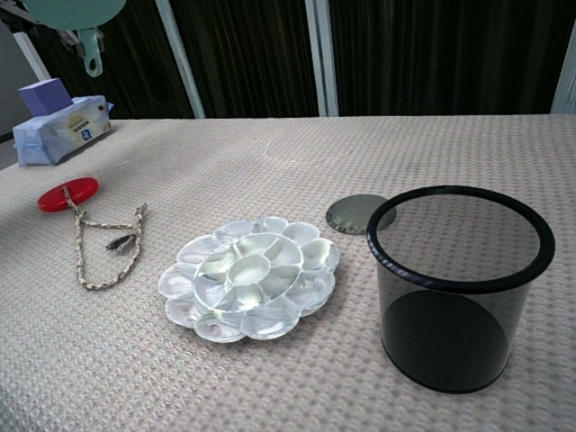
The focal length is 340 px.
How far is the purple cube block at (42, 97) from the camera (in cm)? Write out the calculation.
Real span: about 9.9 cm
Opposite edges: (27, 105), (65, 88)
Span in pixels = sqrt((65 - 27)^2 + (105 - 88)^2) = 42 px
Depth = focal length * real span / span in pixels = 340 * 9.9 / 42 = 80.1 cm
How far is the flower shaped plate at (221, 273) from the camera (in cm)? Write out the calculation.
Real span: about 16.4 cm
Opposite edges: (157, 285), (332, 273)
Span in pixels = sqrt((332 - 157)^2 + (285 - 273)^2) = 175 px
Depth = focal length * real span / span in pixels = 340 * 16.4 / 175 = 31.9 cm
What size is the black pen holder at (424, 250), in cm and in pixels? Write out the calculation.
Real span: about 12.6 cm
Opposite edges: (402, 373), (483, 188)
Span in pixels = sqrt((483 - 402)^2 + (373 - 188)^2) = 202 px
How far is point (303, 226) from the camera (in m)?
0.35
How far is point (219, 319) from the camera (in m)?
0.28
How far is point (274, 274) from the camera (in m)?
0.31
